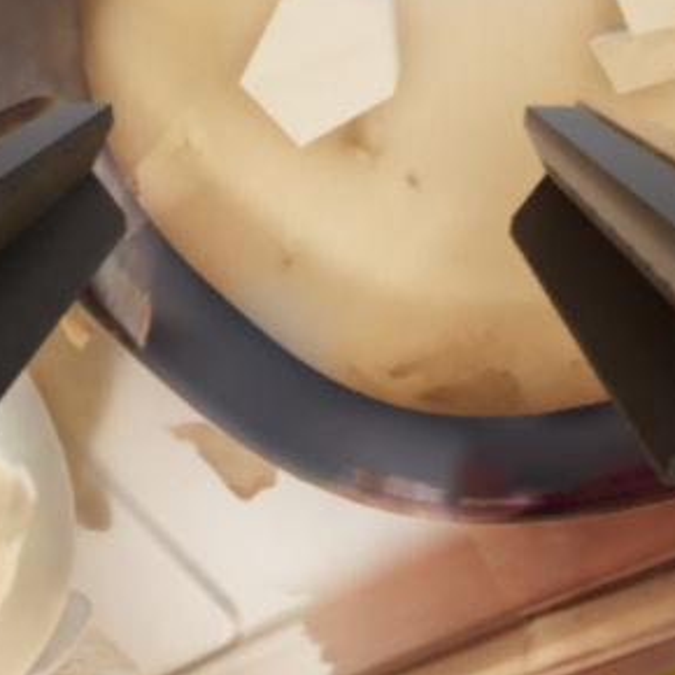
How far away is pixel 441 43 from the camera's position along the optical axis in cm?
20.3

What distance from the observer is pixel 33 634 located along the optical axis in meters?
0.212

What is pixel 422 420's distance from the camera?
242 millimetres

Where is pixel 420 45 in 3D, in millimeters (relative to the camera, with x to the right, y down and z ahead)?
(21, -75, 204)

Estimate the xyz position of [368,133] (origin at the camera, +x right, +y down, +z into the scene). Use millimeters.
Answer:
(8, -56, 215)

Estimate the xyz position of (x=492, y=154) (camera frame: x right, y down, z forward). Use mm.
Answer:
(42, -49, 211)

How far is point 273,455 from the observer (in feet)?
0.702

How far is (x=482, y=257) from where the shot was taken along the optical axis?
0.223 metres

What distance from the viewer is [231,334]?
0.235 metres

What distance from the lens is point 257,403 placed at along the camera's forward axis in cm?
22.2

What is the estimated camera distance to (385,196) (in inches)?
8.73

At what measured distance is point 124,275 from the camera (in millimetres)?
217
